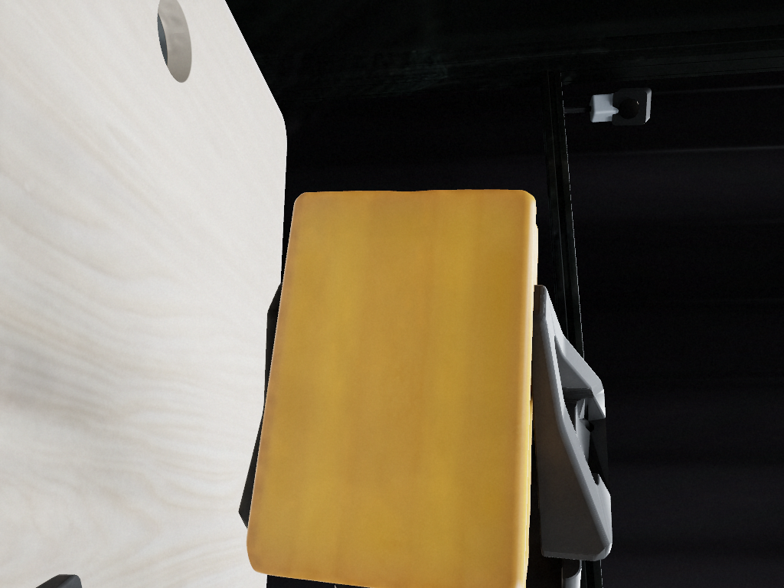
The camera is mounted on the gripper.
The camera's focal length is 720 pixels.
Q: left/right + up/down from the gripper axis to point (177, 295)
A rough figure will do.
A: Shift 0.14 meters to the left and 0.07 meters down.
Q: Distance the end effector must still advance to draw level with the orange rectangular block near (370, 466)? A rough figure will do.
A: I'd say 0.07 meters.
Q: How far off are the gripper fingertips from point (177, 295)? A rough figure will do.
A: roughly 0.34 meters
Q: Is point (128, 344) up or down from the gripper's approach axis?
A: The gripper should go down.
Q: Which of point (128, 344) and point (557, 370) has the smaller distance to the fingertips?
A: closer: point (557, 370)
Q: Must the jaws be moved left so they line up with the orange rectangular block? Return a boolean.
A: true
